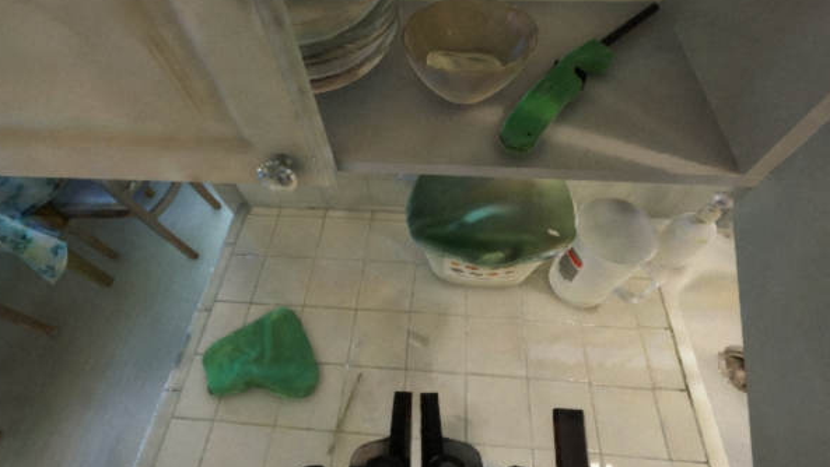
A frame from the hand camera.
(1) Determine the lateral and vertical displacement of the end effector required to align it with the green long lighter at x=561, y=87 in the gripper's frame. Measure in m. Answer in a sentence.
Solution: The sideways and vertical offset from the gripper's axis to the green long lighter is 0.140 m right and 0.173 m up.
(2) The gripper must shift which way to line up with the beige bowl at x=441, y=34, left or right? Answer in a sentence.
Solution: Horizontally, the beige bowl at x=441, y=34 is offset from the gripper to the right.
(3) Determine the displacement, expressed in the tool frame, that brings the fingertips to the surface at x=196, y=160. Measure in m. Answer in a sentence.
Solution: Using the gripper's own axes, the move from the fingertips to the surface at x=196, y=160 is 0.191 m left, 0.104 m up and 0.201 m forward.
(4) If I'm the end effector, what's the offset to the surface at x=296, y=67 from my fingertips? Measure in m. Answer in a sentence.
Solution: Getting the fingertips onto the surface at x=296, y=67 requires moving 0.081 m left, 0.165 m up and 0.131 m forward.
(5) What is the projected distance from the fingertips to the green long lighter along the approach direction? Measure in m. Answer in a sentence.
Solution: The gripper's remaining advance to be level with the green long lighter is 0.245 m.
